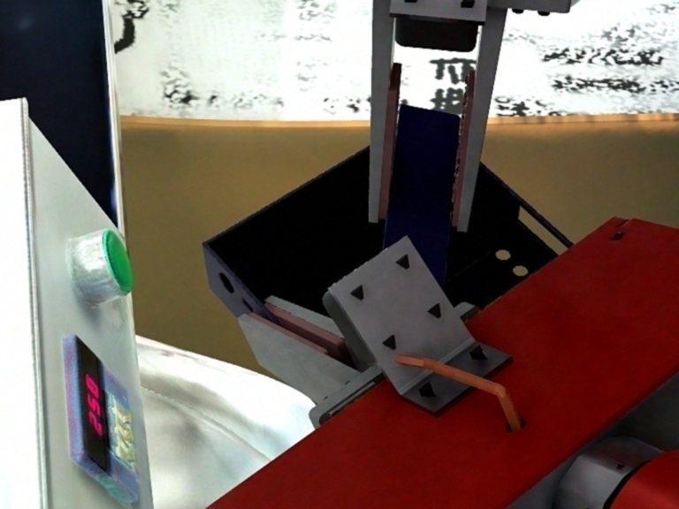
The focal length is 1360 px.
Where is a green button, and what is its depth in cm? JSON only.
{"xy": [118, 257], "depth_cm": 55.2}
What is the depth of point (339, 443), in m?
0.360
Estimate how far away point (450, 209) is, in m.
0.487
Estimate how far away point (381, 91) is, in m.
0.452
